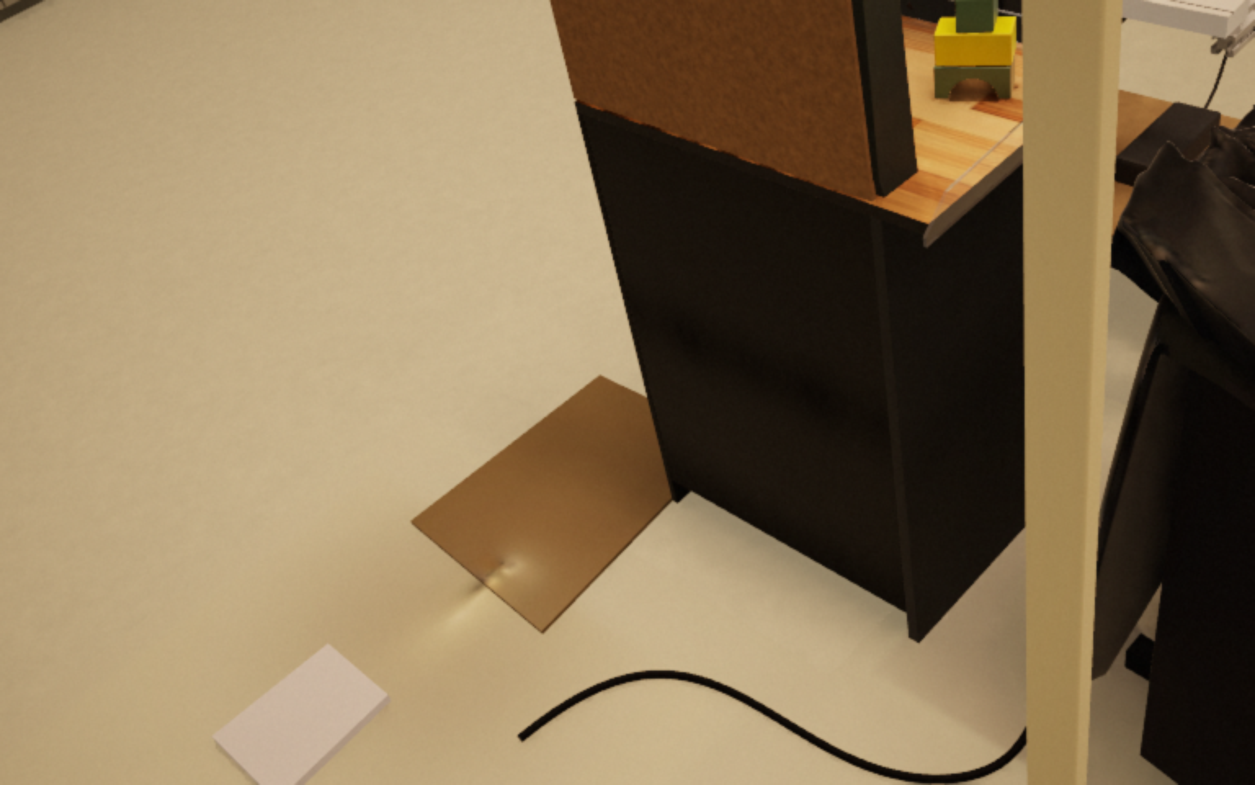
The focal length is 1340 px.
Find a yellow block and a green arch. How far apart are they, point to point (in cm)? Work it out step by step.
Yellow block: at (960, 49), depth ≈ 106.6 cm
Green arch: at (1004, 87), depth ≈ 107.6 cm
Gap across the image ≈ 4.7 cm
Depth gap = 107.6 − 106.6 = 1.0 cm
Distance = √(gap across the image² + depth gap²) = √(4.7² + 1.0²) = 4.8 cm
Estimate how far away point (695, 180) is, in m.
1.16
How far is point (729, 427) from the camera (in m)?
1.38
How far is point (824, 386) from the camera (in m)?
1.21
